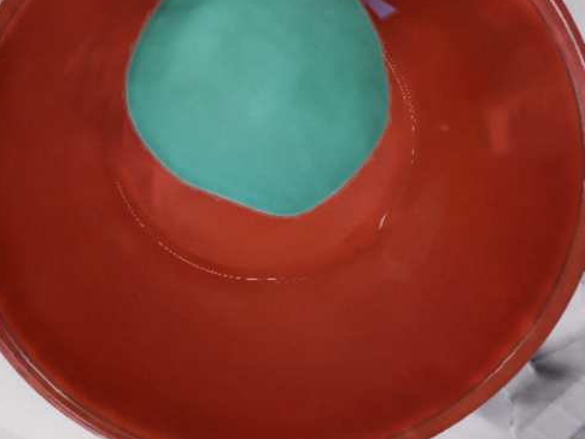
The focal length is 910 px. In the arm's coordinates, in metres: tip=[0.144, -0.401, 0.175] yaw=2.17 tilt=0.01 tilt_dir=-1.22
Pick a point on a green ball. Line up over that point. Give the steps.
Green ball: at (234, 34)
Where the gripper would land: (253, 143)
Gap right in the picture ≈ -0.005 m
Gap up in the picture ≈ 0.025 m
Picture right, in the arm's axes = (cos(yaw), sin(yaw)) = (cos(2.17), sin(2.17)) = (-0.564, 0.826)
Picture up, in the arm's axes = (-sin(yaw), cos(yaw)) = (-0.826, -0.564)
Move = gap right × picture right + gap up × picture up = -0.005 × (-0.564, 0.826) + 0.025 × (-0.826, -0.564) = (-0.018, -0.018) m
Target = tip + move = (0.144, -0.401) + (-0.018, -0.018) = (0.126, -0.419) m
Distance to move = √((-0.018)² + (-0.018)²) = 0.025 m
Lined up to begin with (within 0.02 m)? 0.025 ≥ 0.02, so no
